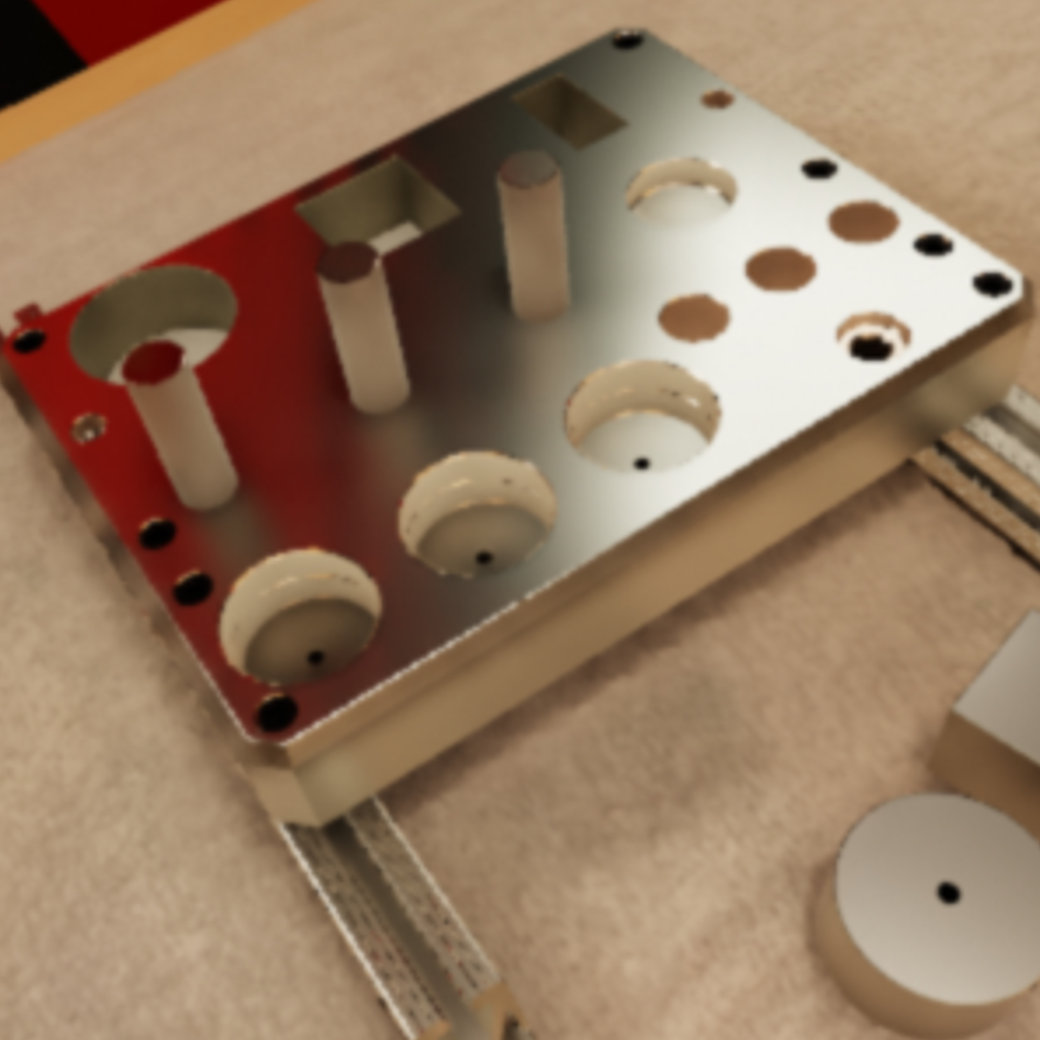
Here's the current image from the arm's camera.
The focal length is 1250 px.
- the silver round metal block at (x=992, y=929) est. width: 6 cm
